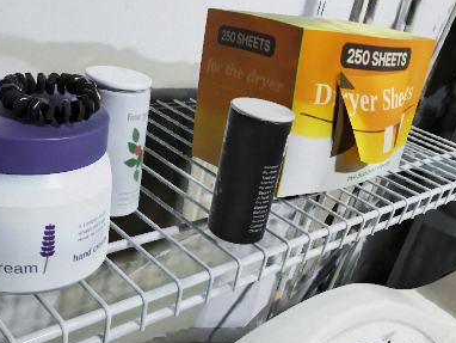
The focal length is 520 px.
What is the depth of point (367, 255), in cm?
139.4
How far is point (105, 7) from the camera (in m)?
0.536
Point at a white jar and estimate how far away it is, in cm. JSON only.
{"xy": [31, 232], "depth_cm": 24.7}
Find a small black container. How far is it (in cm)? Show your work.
Pixel: (246, 204)
Edges: (229, 242), (265, 100)
Apparent size = sqrt((265 - 229)^2 + (242 - 100)^2) = 146 px
Physical size ≈ 9.4 cm
Distance from the camera = focal length * physical size / apparent size = 520 * 9.4 / 146 = 33.5 cm
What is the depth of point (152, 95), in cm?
63.3
